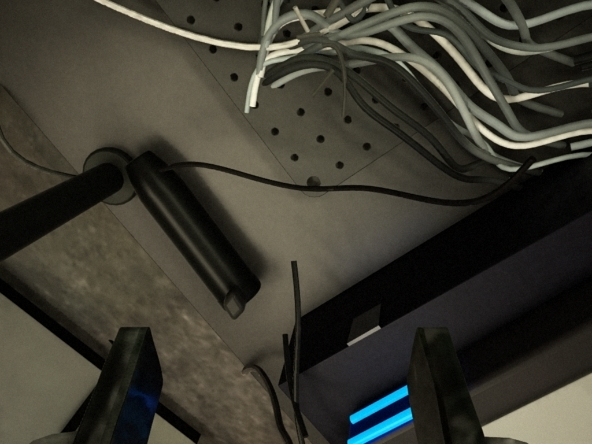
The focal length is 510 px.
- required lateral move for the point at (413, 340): right
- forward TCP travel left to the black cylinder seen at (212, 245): 244 millimeters
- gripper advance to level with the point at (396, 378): 149 millimeters
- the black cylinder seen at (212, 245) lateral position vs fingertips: left by 66 millimeters
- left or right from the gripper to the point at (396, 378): right
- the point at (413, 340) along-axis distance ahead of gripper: 155 millimeters
